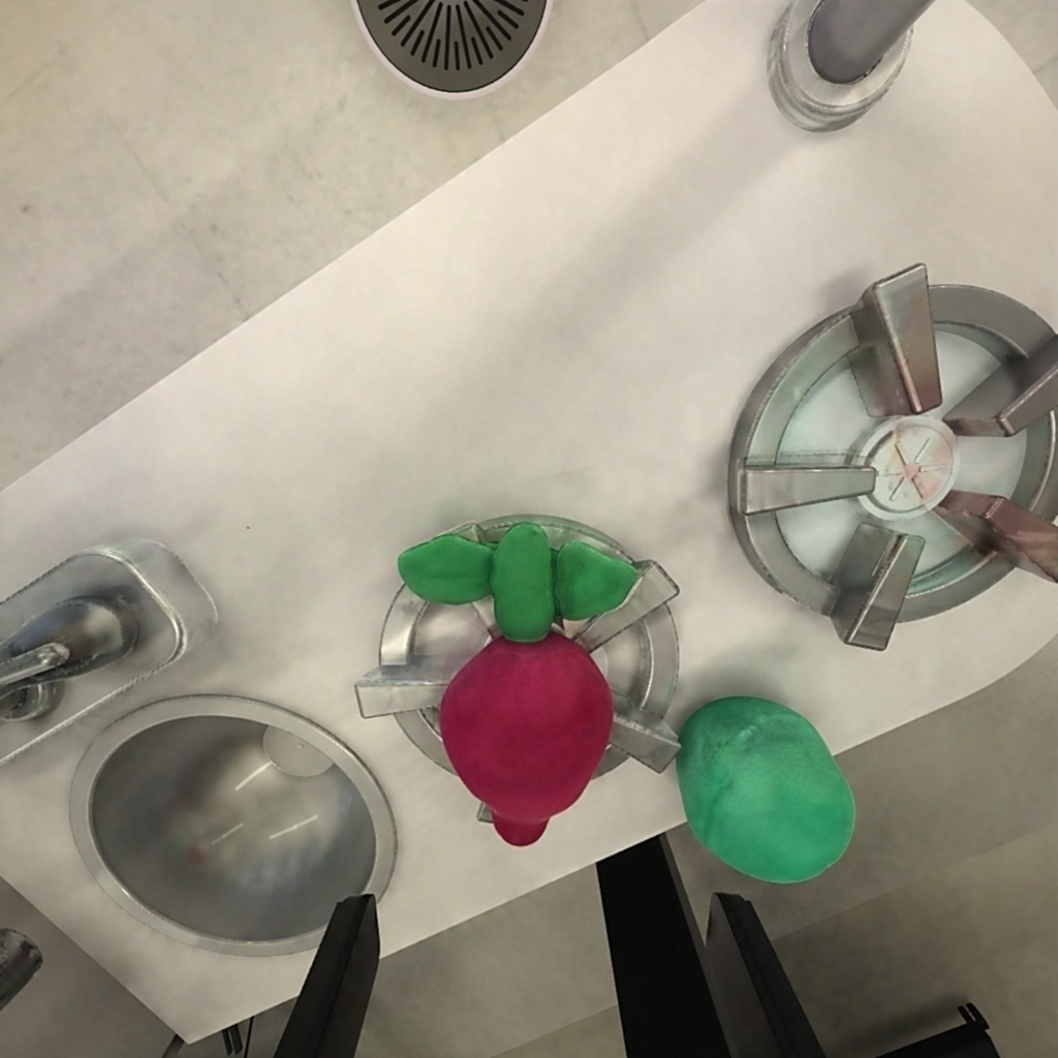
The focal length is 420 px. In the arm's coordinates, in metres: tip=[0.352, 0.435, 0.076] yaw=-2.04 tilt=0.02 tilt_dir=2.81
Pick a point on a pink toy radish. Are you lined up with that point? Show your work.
Pink toy radish: pixel (547, 735)
Spot straight below the gripper: (539, 794)
Error right in the picture ≈ 0.003 m
Error up in the picture ≈ 0.019 m
Picture right, in the arm's axes = (cos(yaw), sin(yaw)) = (cos(-2.04), sin(-2.04)) = (-0.452, -0.892)
Picture up, in the arm's axes = (-sin(yaw), cos(yaw)) = (0.892, -0.452)
Move = error right × picture right + error up × picture up = 0.003 × (-0.452, -0.892) + 0.019 × (0.892, -0.452) = (0.016, -0.011) m
Goal = tip + move = (0.352, 0.435) + (0.016, -0.011) = (0.368, 0.424) m
Distance to move = √(0.016² + (-0.011)²) = 0.019 m
Lined up (within 0.02 m)? 0.019 < 0.02, so yes
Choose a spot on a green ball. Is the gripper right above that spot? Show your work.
Green ball: pixel (746, 761)
Spot straight below the gripper: (539, 794)
Error right in the picture ≈ 0.077 m
Error up in the picture ≈ -0.009 m, ignoring height (the point only appears above the landing spot because of the viewpoint)
Picture right, in the arm's axes = (cos(yaw), sin(yaw)) = (cos(-2.04), sin(-2.04)) = (-0.452, -0.892)
Picture up, in the arm's axes = (-sin(yaw), cos(yaw)) = (0.892, -0.452)
Move = error right × picture right + error up × picture up = 0.077 × (-0.452, -0.892) + (-0.009) × (0.892, -0.452) = (-0.043, -0.065) m
Goal = tip + move = (0.352, 0.435) + (-0.043, -0.065) = (0.309, 0.370) m
Distance to move = √((-0.043)² + (-0.065)²) = 0.078 m
Lined up (within 0.02 m)? 0.078 ≥ 0.02, so no
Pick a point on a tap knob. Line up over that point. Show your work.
Tap knob: pixel (62, 628)
Spot straight below the gripper: (539, 794)
Error right in the picture ≈ -0.167 m
Error up in the picture ≈ 0.043 m
Picture right, in the arm's axes = (cos(yaw), sin(yaw)) = (cos(-2.04), sin(-2.04)) = (-0.452, -0.892)
Picture up, in the arm's axes = (-sin(yaw), cos(yaw)) = (0.892, -0.452)
Move = error right × picture right + error up × picture up = -0.167 × (-0.452, -0.892) + 0.043 × (0.892, -0.452) = (0.114, 0.130) m
Goal = tip + move = (0.352, 0.435) + (0.114, 0.130) = (0.466, 0.565) m
Distance to move = √(0.114² + 0.130²) = 0.173 m
Lined up already (within 0.02 m)? 0.173 ≥ 0.02, so no
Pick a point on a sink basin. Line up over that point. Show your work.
Sink basin: pixel (250, 823)
Spot straight below the gripper: (539, 794)
Error right in the picture ≈ -0.184 m
Error up in the picture ≈ -0.136 m
Picture right, in the arm's axes = (cos(yaw), sin(yaw)) = (cos(-2.04), sin(-2.04)) = (-0.452, -0.892)
Picture up, in the arm's axes = (-sin(yaw), cos(yaw)) = (0.892, -0.452)
Move = error right × picture right + error up × picture up = -0.184 × (-0.452, -0.892) + (-0.136) × (0.892, -0.452) = (-0.038, 0.226) m
Goal = tip + move = (0.352, 0.435) + (-0.038, 0.226) = (0.314, 0.661) m
Distance to move = √((-0.038)² + 0.226²) = 0.229 m
Lined up already (within 0.02 m)? 0.229 ≥ 0.02, so no
